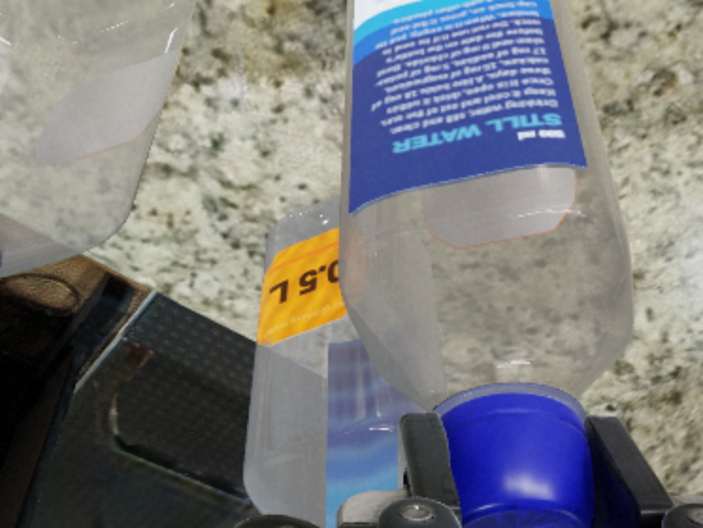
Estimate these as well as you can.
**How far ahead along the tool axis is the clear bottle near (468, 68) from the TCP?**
Roughly 5 cm.

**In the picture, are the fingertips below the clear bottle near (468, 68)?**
Yes.

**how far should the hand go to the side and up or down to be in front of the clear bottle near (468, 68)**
Left 0 cm, up 7 cm.

